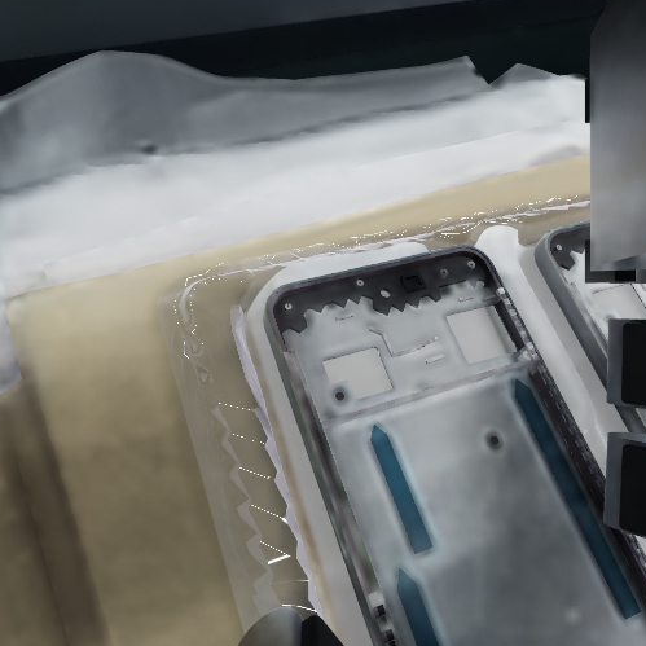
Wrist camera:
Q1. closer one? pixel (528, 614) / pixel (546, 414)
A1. pixel (528, 614)

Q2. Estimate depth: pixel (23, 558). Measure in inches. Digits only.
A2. 5.6

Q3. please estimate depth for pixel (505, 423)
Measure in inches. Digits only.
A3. 6.9

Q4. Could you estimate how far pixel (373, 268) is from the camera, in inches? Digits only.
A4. 7.3

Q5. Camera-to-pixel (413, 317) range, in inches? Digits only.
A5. 7.4

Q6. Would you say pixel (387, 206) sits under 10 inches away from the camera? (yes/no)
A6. yes

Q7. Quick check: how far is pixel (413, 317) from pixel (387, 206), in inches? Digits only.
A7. 1.8

